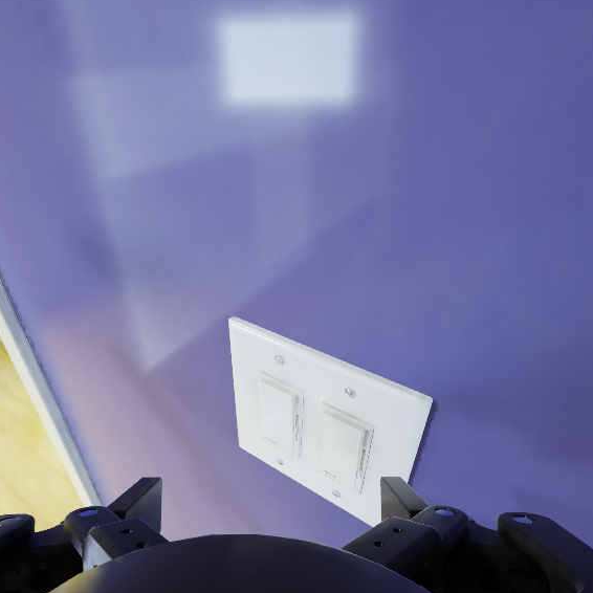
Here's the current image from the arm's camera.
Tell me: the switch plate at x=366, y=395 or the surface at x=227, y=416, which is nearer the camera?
the switch plate at x=366, y=395
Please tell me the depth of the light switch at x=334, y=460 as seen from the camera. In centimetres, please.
24.6 cm
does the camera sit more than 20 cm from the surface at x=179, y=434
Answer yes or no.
yes
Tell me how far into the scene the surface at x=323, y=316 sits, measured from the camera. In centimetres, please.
21.1 cm
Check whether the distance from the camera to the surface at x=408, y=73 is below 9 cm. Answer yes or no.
no
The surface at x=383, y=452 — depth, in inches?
8.8 in
